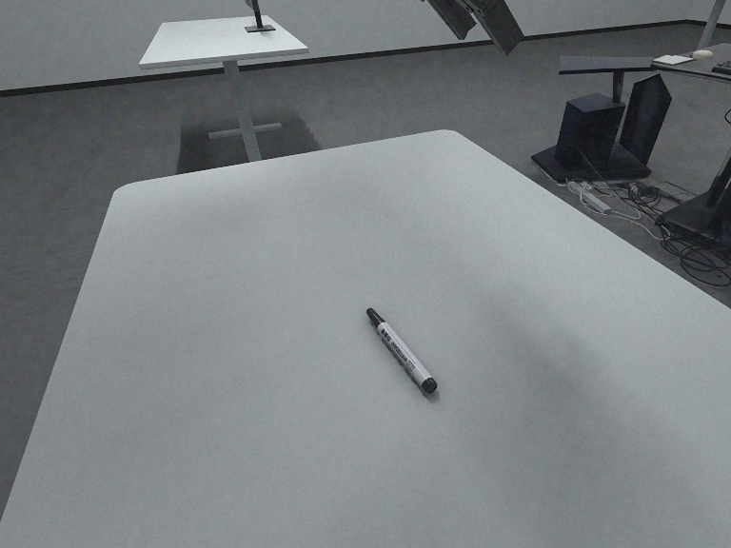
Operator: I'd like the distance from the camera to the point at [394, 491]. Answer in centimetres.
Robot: 32.8 cm
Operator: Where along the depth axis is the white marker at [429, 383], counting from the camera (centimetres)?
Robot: 38.8 cm
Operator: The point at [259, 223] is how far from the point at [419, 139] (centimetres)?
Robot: 46.7 cm
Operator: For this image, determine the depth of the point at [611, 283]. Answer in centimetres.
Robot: 50.0 cm
